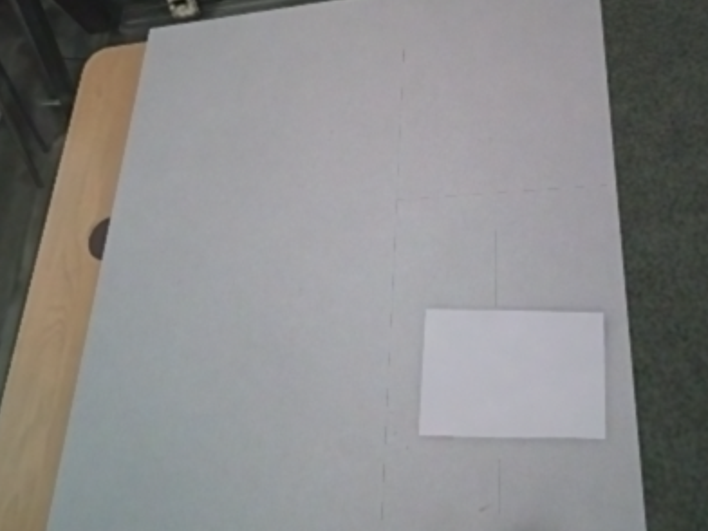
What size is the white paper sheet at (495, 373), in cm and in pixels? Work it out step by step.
Actual span ≈ 14.5 cm
Edges: (422, 372), (604, 375)
Apparent span = sqrt((604 - 422)^2 + (375 - 372)^2) = 182 px
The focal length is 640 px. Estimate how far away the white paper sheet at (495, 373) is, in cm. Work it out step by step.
Depth = focal length * actual span / apparent span = 640 * 14.5 / 182 = 51.0 cm
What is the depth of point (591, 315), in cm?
51.2
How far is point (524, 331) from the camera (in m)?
0.520
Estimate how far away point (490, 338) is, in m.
0.524
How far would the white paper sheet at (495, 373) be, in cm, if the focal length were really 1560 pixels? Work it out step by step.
Depth = focal length * actual span / apparent span = 1560 * 14.5 / 182 = 124.3 cm
